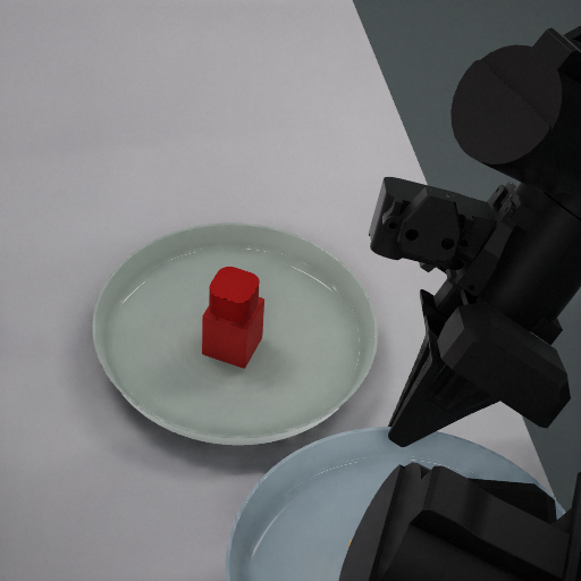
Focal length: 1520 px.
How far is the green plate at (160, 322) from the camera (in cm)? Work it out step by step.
Real size ≈ 18.1 cm
Opposite edges: (93, 333), (377, 333)
Size in pixels = 377 - 93 = 284 px
Distance from the camera = focal length × real size / size in pixels = 1520 × 18.1 / 284 = 96.9 cm
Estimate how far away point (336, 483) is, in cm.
81.0
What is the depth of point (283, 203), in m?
1.078
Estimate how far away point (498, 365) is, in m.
0.703
